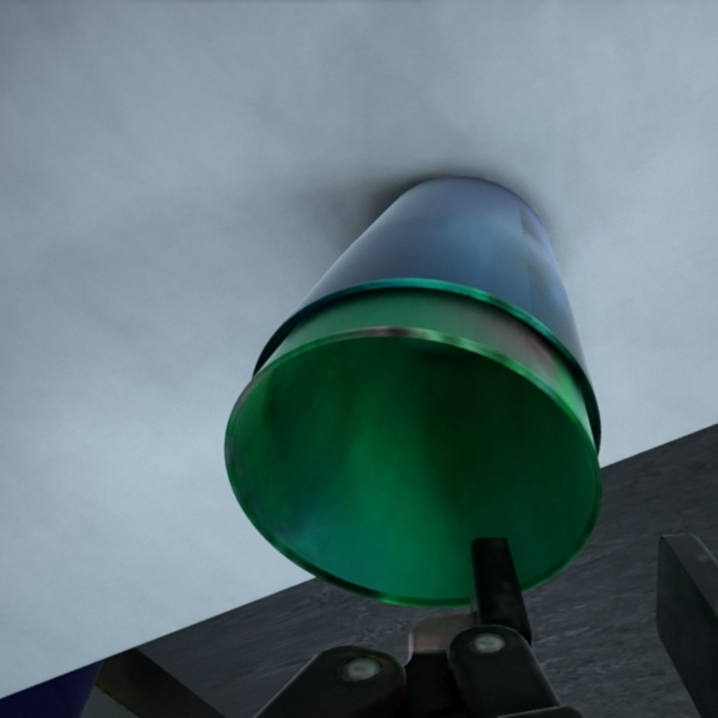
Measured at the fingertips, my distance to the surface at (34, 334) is 8.6 in.
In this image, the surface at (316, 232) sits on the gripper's left.
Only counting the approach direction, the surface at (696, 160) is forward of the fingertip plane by 3.1 in.
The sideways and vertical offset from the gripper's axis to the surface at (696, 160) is 1.7 in right and 3.2 in up.
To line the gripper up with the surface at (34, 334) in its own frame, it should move 6.5 in left and 0.9 in up.
